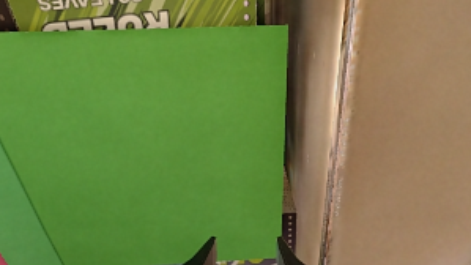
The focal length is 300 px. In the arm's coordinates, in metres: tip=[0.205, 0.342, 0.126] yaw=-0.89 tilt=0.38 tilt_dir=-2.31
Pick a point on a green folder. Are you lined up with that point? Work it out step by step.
Green folder: at (73, 194)
Where the gripper would land: (242, 163)
Offset right in the picture ≈ -0.138 m
Offset up in the picture ≈ -0.024 m
Picture right, in the arm's axes = (cos(yaw), sin(yaw)) = (cos(-0.89), sin(-0.89)) = (0.629, -0.777)
Picture up, in the arm's axes = (-sin(yaw), cos(yaw)) = (0.777, 0.629)
Move = offset right × picture right + offset up × picture up = -0.138 × (0.629, -0.777) + (-0.024) × (0.777, 0.629) = (-0.105, 0.092) m
New position = tip + move = (0.205, 0.342) + (-0.105, 0.092) = (0.100, 0.434) m
Length of the move = √((-0.105)² + 0.092²) = 0.140 m
Lined up (within 0.02 m)? 0.140 ≥ 0.02, so no
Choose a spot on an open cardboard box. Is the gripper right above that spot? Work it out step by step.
Open cardboard box: at (405, 224)
Where the gripper would land: (242, 163)
Offset right in the picture ≈ 0.118 m
Offset up in the picture ≈ -0.030 m
Picture right, in the arm's axes = (cos(yaw), sin(yaw)) = (cos(-0.89), sin(-0.89)) = (0.629, -0.777)
Picture up, in the arm's axes = (-sin(yaw), cos(yaw)) = (0.777, 0.629)
Move = offset right × picture right + offset up × picture up = 0.118 × (0.629, -0.777) + (-0.030) × (0.777, 0.629) = (0.051, -0.111) m
New position = tip + move = (0.205, 0.342) + (0.051, -0.111) = (0.256, 0.231) m
Length of the move = √(0.051² + (-0.111)²) = 0.122 m
Lined up (within 0.02 m)? 0.122 ≥ 0.02, so no
